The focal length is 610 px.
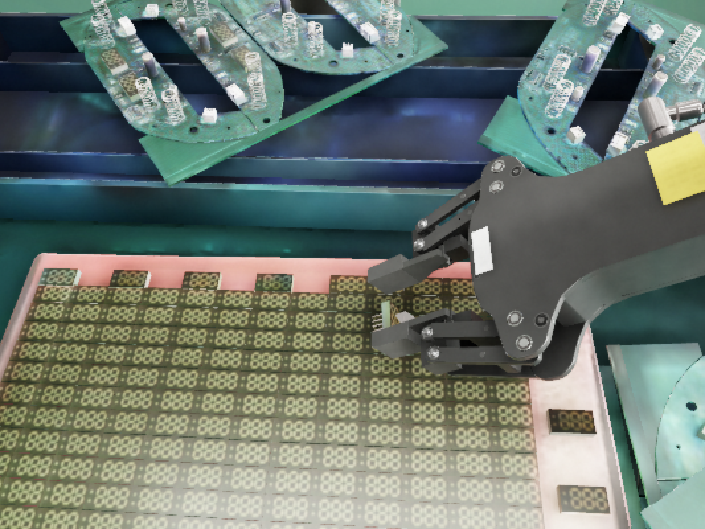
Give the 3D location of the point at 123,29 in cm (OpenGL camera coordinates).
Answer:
(-15.0, 15.4, -39.6)

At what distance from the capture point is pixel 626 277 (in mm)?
209

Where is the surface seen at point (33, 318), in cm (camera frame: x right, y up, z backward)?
(-15.9, -2.7, -29.9)

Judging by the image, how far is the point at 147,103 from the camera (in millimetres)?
362

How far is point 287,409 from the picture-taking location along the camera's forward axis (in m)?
0.27

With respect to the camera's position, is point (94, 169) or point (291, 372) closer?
point (291, 372)

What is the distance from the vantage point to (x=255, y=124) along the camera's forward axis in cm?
35.3

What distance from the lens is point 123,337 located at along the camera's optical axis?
11.50 inches

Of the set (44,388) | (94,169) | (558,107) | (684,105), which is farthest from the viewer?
(94,169)

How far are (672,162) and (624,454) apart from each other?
0.14m

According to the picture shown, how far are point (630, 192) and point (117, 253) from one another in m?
0.27

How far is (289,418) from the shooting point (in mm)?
268

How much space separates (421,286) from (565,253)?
9.9 centimetres

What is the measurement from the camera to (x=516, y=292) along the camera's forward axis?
0.22 meters

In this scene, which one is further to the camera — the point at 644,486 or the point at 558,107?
the point at 558,107

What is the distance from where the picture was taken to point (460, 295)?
0.987 ft

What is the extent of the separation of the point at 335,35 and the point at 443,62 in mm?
78
